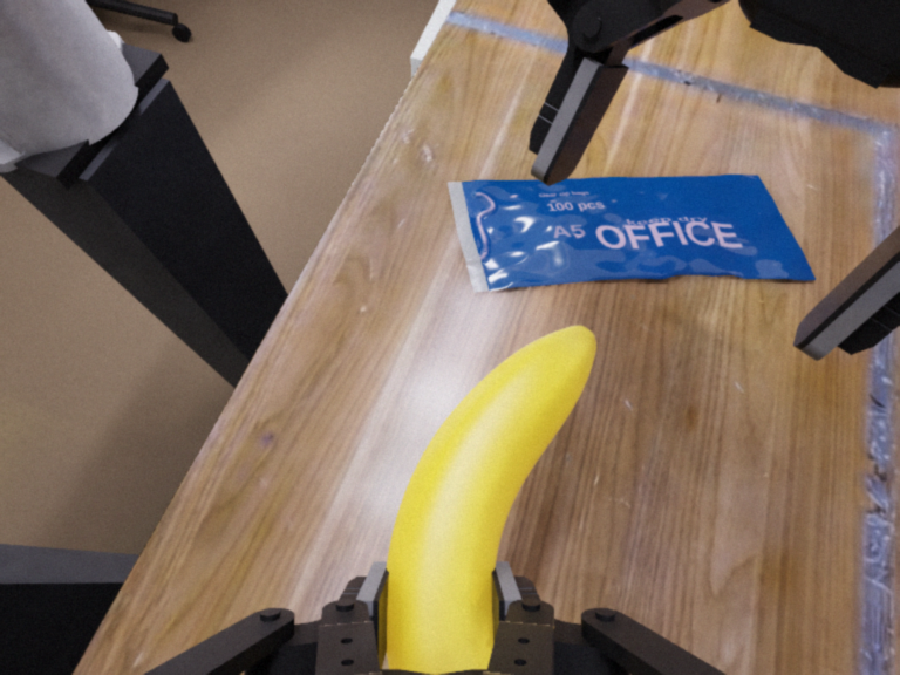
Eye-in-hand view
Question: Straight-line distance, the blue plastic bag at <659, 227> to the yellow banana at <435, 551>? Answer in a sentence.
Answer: The straight-line distance between the blue plastic bag at <659, 227> and the yellow banana at <435, 551> is 38.7 cm.

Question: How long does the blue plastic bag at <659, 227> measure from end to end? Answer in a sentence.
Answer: End to end, the blue plastic bag at <659, 227> spans about 29.0 cm.

